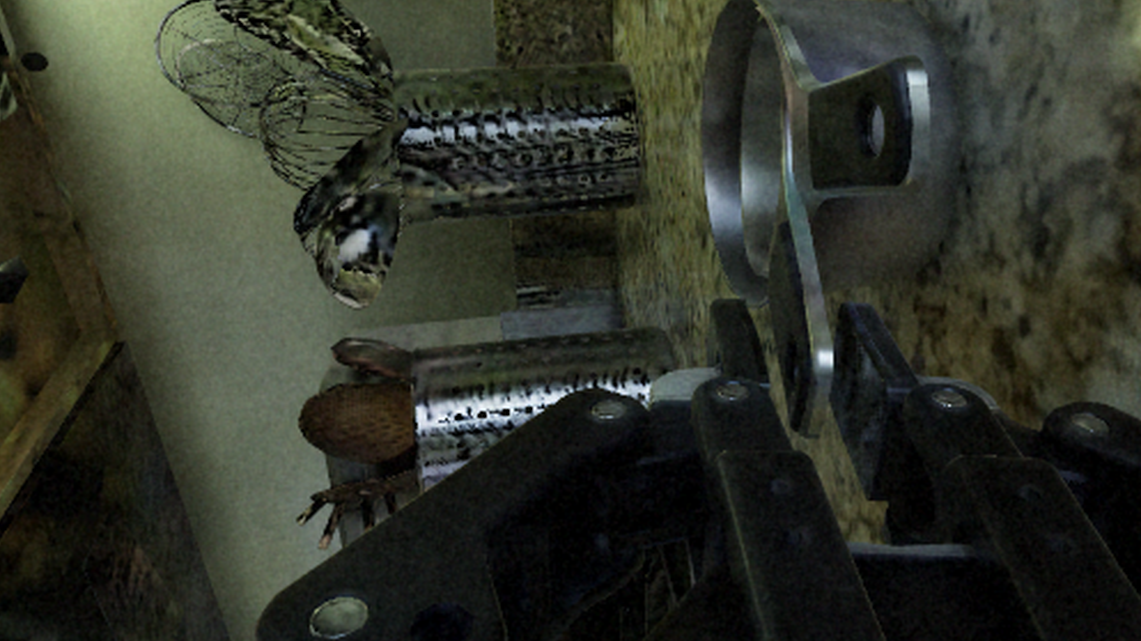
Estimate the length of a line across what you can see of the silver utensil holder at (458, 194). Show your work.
True span ≈ 11.5 cm
Edge pixels: (514, 67), (520, 218)
Apparent span = √((520 - 514)² + (218 - 67)²) = 151 px
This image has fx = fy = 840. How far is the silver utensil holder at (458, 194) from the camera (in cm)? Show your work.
Depth = focal length × true span / apparent span = 840 × 11.5 / 151 = 64.0 cm
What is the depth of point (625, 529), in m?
0.121
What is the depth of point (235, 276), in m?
0.805
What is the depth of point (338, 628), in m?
0.079
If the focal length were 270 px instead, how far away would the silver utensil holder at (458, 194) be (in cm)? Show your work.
Depth = focal length × true span / apparent span = 270 × 11.5 / 151 = 20.6 cm
